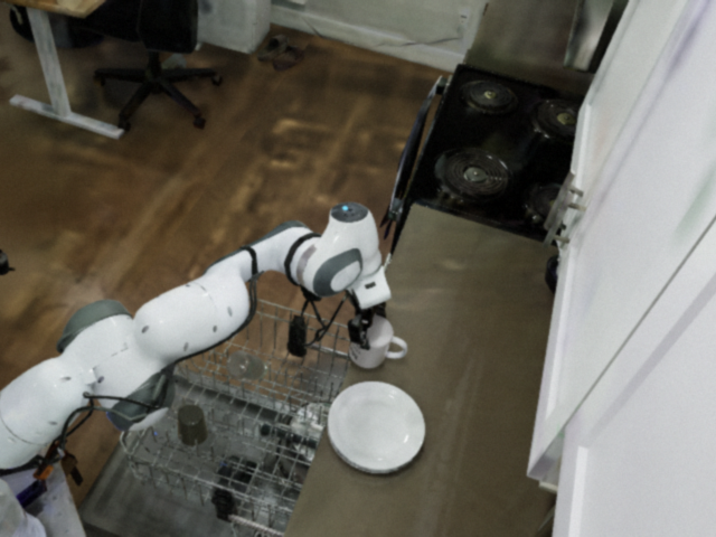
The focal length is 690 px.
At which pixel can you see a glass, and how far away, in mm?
[198,430], 1691 mm

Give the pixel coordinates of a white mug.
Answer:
(385, 336)

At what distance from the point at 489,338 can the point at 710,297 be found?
1.12 meters

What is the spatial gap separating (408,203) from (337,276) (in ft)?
2.50

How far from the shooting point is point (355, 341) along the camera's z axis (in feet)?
4.66

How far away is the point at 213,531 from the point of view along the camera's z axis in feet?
6.55

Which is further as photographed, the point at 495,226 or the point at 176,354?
the point at 495,226

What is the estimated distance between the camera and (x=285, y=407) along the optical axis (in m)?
2.25

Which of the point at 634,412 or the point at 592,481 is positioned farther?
the point at 592,481

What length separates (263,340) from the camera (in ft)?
8.78

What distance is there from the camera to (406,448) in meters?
1.42

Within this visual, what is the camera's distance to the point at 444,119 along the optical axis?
7.286ft

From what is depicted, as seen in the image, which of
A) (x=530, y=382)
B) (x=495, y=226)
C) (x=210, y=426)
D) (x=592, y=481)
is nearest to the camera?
(x=592, y=481)

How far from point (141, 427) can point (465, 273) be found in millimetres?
984

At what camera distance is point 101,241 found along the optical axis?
2.90 meters

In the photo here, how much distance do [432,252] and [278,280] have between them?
1.18m

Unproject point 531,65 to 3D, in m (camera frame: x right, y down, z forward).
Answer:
(0.616, -0.720, 2.484)

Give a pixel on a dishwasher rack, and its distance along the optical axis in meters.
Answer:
(269, 430), 1.780 meters

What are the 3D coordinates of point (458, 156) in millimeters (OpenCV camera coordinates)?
(299, -336, 2087)

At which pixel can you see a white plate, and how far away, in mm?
(382, 436), 1431 mm

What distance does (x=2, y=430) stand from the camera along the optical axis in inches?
39.24

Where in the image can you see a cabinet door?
(596,131)
